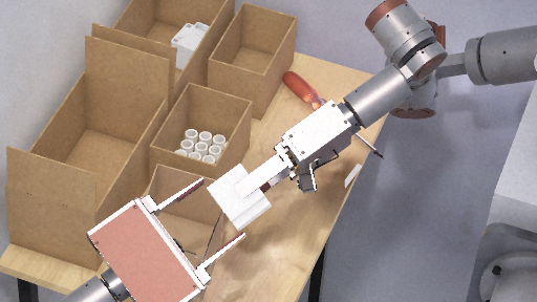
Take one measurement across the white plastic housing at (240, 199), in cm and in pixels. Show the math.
Real size ≈ 7.3 cm
Edge pixels: (223, 175), (255, 219)
Size in pixels = √((255 - 223)² + (219 - 175)²) = 54 px
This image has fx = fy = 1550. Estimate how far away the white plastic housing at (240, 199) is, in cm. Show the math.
Depth = focal length · real size / size in pixels = 1550 · 7.3 / 54 = 209.5 cm
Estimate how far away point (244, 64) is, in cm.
267.4
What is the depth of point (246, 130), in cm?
248.8
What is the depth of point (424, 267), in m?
2.974
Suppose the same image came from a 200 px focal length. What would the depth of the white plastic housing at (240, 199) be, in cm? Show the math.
Depth = focal length · real size / size in pixels = 200 · 7.3 / 54 = 27.0 cm
